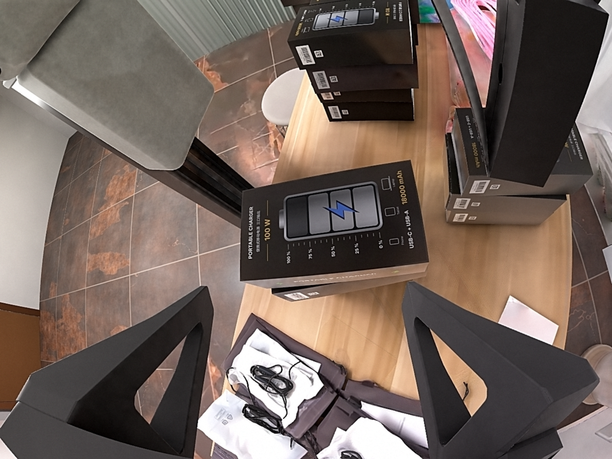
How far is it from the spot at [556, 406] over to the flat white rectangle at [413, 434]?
45.1 centimeters
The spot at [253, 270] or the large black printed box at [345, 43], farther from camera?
the large black printed box at [345, 43]
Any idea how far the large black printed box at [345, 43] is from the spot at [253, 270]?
33.5 centimeters
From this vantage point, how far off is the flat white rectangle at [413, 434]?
36.4 centimeters
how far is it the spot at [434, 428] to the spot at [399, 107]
55.2 centimeters
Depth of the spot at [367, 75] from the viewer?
42.5 centimeters
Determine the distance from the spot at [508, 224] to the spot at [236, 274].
121.5 centimeters
